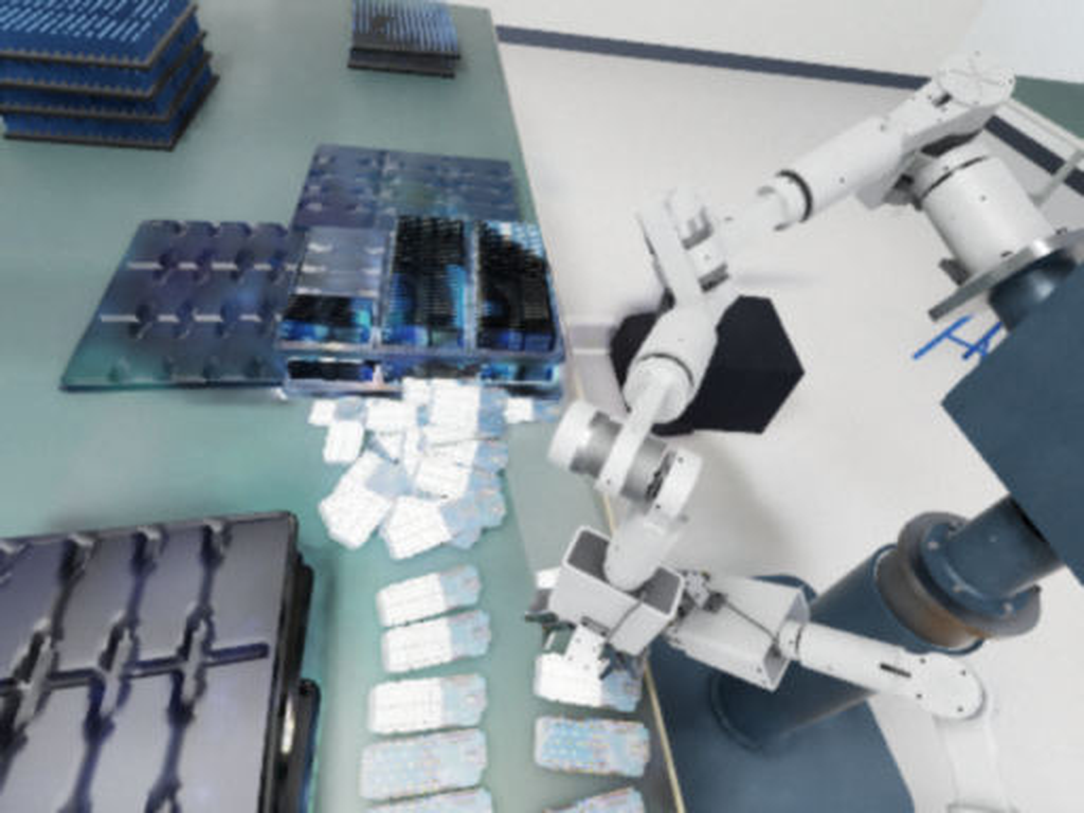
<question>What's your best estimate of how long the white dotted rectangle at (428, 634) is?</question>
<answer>About 2.8 in</answer>
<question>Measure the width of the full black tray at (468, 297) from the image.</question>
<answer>About 17.2 in</answer>
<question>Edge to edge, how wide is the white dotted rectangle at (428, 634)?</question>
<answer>About 1.8 in</answer>
